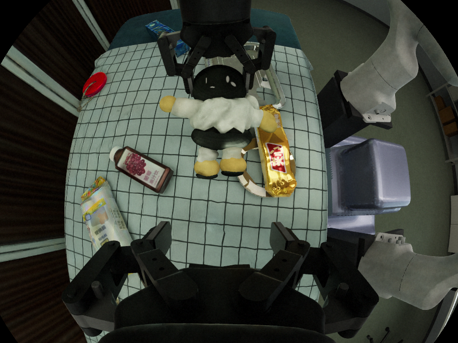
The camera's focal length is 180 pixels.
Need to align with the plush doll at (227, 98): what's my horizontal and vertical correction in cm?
0.8 cm to the right, 14.0 cm up.

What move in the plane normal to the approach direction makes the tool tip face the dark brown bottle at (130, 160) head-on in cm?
19.1 cm to the left, 5.7 cm up.

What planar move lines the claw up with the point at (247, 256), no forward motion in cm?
5.4 cm to the right, 14.6 cm down.

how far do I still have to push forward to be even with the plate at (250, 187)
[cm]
21.2 cm.

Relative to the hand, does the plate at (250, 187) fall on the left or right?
Right.

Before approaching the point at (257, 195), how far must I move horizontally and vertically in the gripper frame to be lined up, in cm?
7.3 cm to the right, 1.9 cm down.

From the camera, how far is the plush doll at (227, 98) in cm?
21.2 cm.

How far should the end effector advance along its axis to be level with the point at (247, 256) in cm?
17.6 cm.

